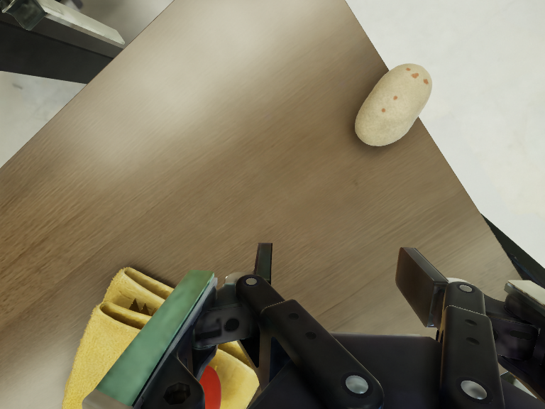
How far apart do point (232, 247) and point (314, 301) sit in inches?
3.68

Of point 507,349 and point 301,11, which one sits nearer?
point 507,349

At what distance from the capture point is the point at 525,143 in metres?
0.93

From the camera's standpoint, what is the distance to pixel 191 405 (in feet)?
0.22

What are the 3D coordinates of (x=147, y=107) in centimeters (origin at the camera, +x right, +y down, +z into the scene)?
(-10.2, -7.9, 25.8)

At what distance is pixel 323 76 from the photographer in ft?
0.81

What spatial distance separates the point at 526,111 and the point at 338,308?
97.3 cm

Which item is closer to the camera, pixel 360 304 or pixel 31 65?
pixel 360 304

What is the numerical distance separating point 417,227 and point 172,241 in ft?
0.72

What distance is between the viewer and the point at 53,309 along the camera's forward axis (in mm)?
311

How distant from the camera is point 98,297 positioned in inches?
12.06

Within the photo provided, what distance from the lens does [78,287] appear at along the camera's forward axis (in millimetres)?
304

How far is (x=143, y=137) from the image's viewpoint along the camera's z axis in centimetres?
26.4

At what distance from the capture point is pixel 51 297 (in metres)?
0.31

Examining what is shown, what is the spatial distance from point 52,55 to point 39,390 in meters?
0.45

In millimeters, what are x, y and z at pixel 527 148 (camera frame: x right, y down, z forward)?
(756, -167, 936)

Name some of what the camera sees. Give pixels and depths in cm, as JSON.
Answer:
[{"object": "beige potato", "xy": [398, 101], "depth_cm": 21.4}]

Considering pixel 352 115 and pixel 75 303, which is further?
pixel 75 303
